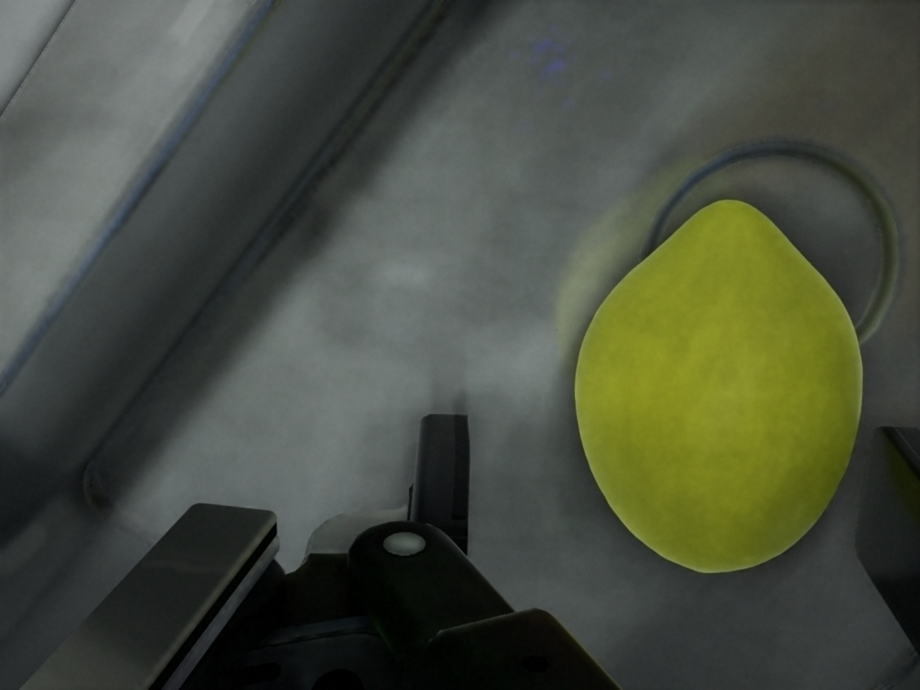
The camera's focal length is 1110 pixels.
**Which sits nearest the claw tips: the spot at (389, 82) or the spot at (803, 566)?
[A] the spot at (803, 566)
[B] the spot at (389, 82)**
A

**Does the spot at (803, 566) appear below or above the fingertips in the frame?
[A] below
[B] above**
A

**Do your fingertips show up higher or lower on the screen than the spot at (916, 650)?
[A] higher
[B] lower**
A

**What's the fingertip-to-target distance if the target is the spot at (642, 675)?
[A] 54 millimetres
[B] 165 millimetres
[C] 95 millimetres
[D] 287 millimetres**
A

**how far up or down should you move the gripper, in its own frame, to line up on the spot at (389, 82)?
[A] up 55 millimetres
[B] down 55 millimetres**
A

